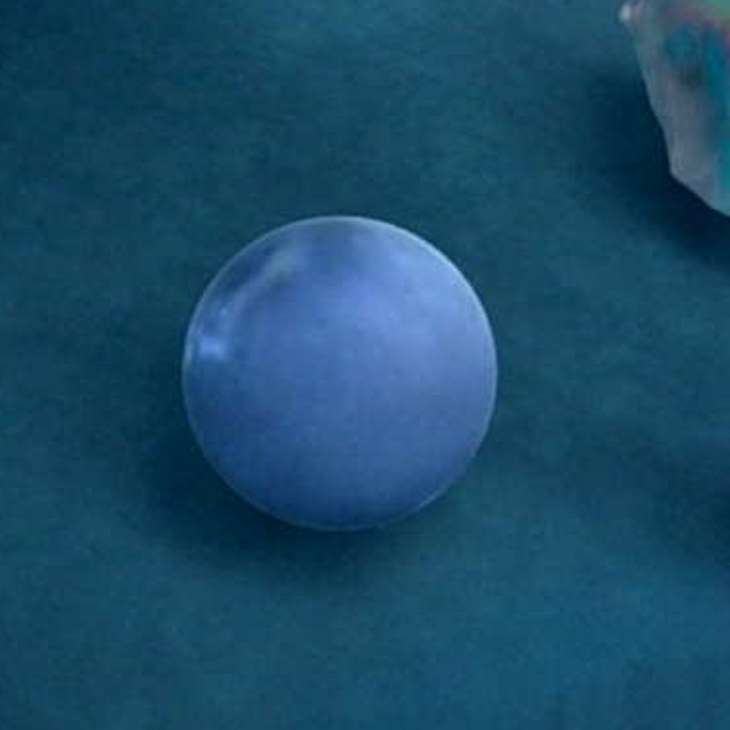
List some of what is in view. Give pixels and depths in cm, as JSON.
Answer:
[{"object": "purple blue ball", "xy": [316, 339], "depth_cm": 19.6}]

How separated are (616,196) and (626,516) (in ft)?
0.438

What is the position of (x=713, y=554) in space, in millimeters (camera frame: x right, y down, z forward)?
(81, 44, 265)

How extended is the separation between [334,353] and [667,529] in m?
0.111

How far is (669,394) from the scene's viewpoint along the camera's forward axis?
301 mm

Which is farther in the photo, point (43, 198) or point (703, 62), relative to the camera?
point (703, 62)

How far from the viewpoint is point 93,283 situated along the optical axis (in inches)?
10.68

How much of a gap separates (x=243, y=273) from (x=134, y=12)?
18.9 cm

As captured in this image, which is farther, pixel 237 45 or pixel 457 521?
pixel 237 45

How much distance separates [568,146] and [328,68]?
8.3cm

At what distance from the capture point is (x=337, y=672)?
21.5 cm

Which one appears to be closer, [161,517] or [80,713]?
[80,713]

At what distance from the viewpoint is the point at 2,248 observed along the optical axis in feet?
0.889

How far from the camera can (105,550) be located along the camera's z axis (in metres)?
0.220

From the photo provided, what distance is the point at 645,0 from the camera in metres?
0.368

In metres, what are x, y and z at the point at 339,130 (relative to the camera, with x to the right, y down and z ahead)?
(-0.008, -0.072, 0.347)

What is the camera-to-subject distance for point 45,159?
0.299m

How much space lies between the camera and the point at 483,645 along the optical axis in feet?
0.751
